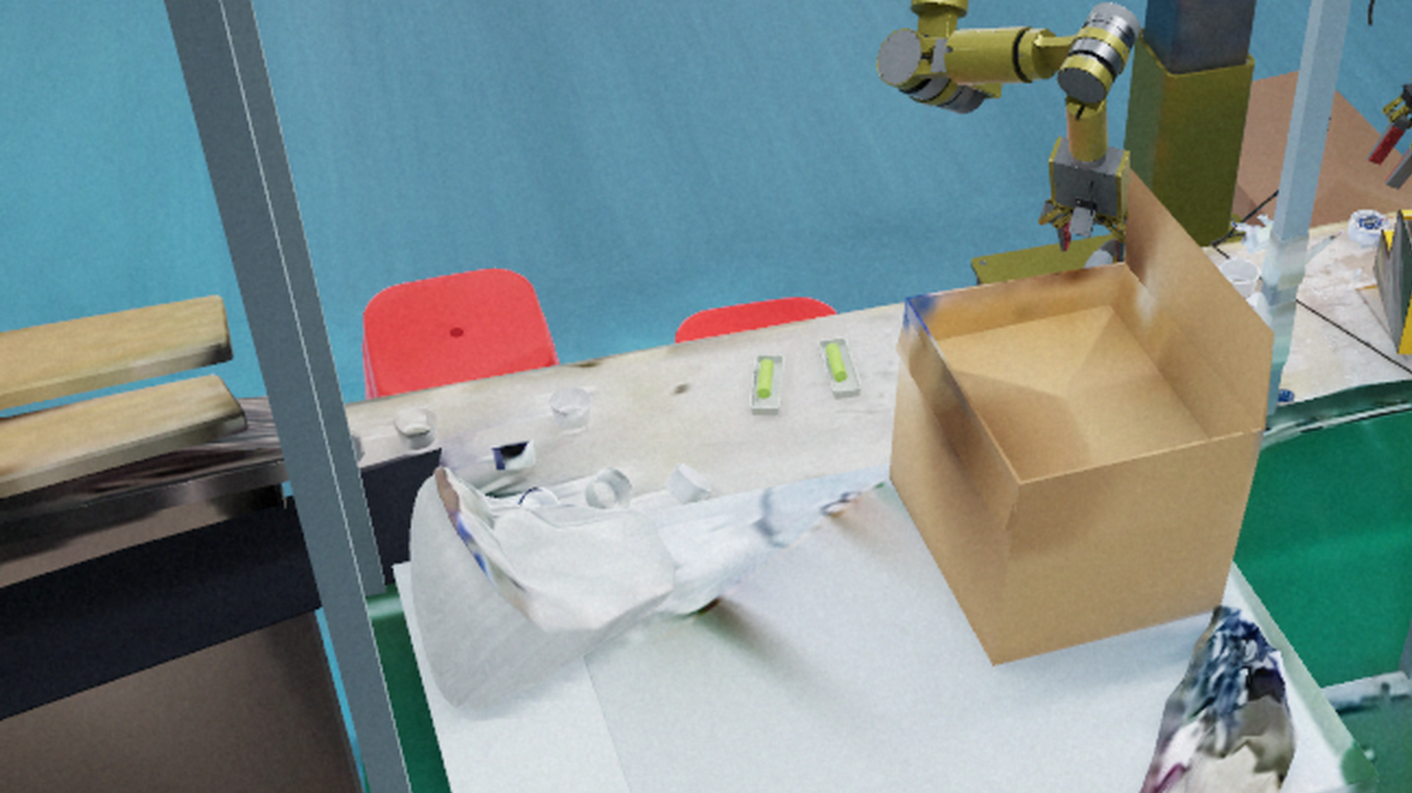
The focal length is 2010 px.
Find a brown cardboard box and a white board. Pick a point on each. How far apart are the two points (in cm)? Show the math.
Brown cardboard box: pixel (1032, 516), depth ≈ 203.9 cm
White board: pixel (866, 765), depth ≈ 207.9 cm
Offset across the image ≈ 30.8 cm
Depth offset = 207.9 - 203.9 = 4.0 cm
Total distance = √(offset across the image² + depth offset²) = √(30.8² + 4.0²) = 31.1 cm
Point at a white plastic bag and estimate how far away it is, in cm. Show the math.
Location: (495, 599)
Opposite edges: (411, 578), (629, 625)
Size in the image = √((629 - 411)² + (625 - 578)²) = 223 px
True size ≈ 24.0 cm
Depth = focal length · true size / size in the image = 2010 · 24.0 / 223 = 216.3 cm
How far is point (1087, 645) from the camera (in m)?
2.20
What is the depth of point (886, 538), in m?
2.32
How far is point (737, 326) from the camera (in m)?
3.11
